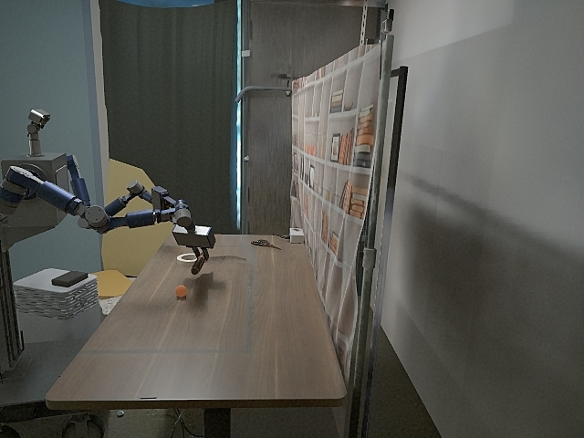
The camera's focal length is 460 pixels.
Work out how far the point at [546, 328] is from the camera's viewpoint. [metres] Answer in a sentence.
Along the camera's viewing axis, the point at [546, 328] is 1.46 meters out.

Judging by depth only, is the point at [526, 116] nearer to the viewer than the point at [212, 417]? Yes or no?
no

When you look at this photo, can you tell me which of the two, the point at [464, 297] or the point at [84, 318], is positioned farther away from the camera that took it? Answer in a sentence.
Between the point at [464, 297] and the point at [84, 318], the greater distance from the camera belongs to the point at [84, 318].

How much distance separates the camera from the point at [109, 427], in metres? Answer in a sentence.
Along the camera's viewing axis, the point at [109, 427] is 2.27 meters out.

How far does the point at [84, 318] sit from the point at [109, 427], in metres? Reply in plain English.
Straight-line distance, the point at [109, 427] to the point at [84, 318]: 0.60 meters.

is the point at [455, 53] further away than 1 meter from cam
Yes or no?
yes

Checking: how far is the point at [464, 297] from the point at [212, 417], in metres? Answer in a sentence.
The point at [464, 297] and the point at [212, 417] sit about 1.32 meters from each other.

